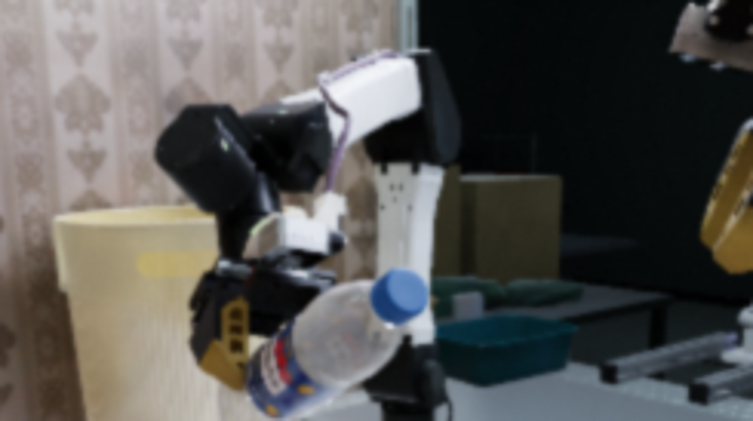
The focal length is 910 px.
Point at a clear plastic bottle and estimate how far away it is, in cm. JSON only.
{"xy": [330, 345], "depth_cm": 54.4}
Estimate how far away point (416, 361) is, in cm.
98.6
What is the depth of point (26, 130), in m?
1.05
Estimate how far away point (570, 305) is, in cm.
216.9
